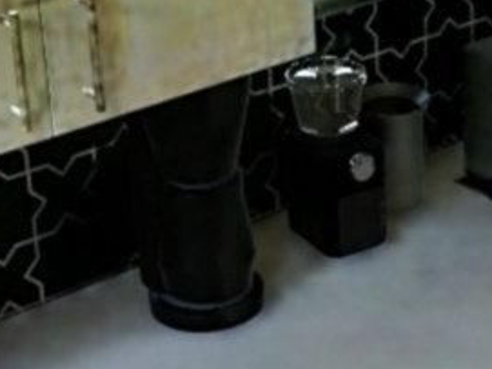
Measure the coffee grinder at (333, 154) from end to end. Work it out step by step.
Actual size: about 31.3 cm
Endpoints: (329, 56), (339, 258)
Size in the image = sqrt((339 - 329)^2 + (258 - 56)^2) = 202 px
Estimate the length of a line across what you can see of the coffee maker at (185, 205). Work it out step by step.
Actual size: about 16.2 cm
Endpoints: (134, 209), (244, 201)
Size in the image = sqrt((244 - 134)^2 + (209 - 201)^2) = 110 px
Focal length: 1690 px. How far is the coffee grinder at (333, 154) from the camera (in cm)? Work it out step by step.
Distance from the camera = focal length * actual size / size in the image = 1690 * 31.3 / 202 = 261.9 cm
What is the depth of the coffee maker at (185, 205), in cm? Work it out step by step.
Distance from the camera = focal length * actual size / size in the image = 1690 * 16.2 / 110 = 248.9 cm
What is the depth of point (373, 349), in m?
2.364
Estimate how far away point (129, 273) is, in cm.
257.4
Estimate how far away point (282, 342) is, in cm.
238.5
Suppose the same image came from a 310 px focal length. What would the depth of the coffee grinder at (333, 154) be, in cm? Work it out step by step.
Distance from the camera = focal length * actual size / size in the image = 310 * 31.3 / 202 = 48.0 cm
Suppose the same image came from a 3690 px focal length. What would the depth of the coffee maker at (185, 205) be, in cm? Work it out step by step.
Distance from the camera = focal length * actual size / size in the image = 3690 * 16.2 / 110 = 543.4 cm
